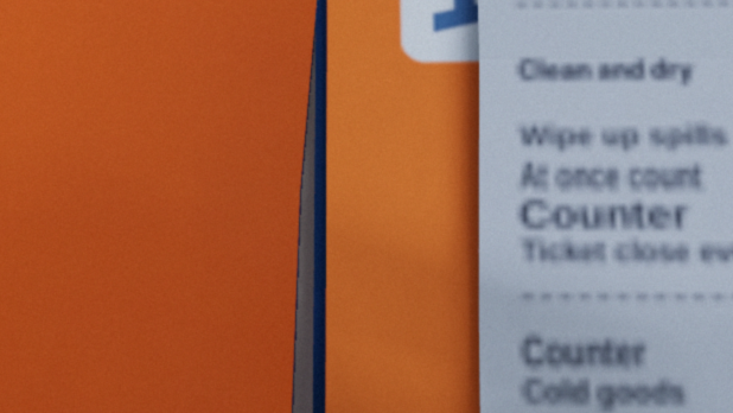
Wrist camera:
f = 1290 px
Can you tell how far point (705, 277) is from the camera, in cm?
about 15.5 centimeters

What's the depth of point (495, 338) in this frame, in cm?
about 15.3 centimeters

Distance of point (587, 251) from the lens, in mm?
about 156 millimeters

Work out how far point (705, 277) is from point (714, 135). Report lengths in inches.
about 0.7 inches

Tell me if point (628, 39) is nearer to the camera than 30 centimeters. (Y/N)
Y

